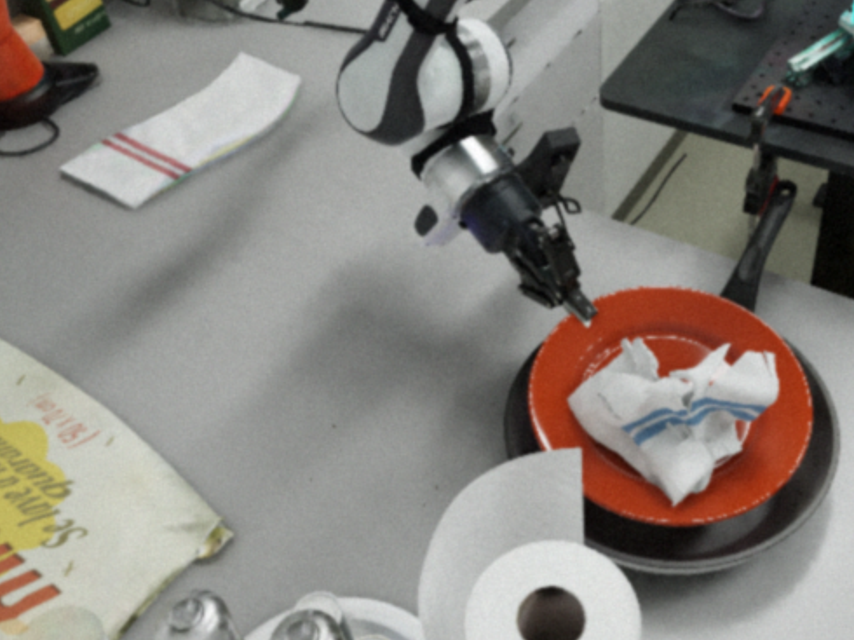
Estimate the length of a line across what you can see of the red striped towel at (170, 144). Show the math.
Physical size ≈ 32.9 cm
Opposite edges: (97, 191), (287, 72)
Apparent size = √((287 - 97)² + (191 - 72)²) = 224 px
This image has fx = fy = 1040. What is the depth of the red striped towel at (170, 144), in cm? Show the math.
Depth = focal length · physical size / apparent size = 1040 · 32.9 / 224 = 152.8 cm
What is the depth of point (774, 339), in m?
1.000
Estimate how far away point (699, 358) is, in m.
1.008
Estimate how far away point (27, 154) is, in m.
1.466
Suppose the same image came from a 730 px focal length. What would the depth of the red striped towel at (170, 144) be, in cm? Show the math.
Depth = focal length · physical size / apparent size = 730 · 32.9 / 224 = 107.2 cm
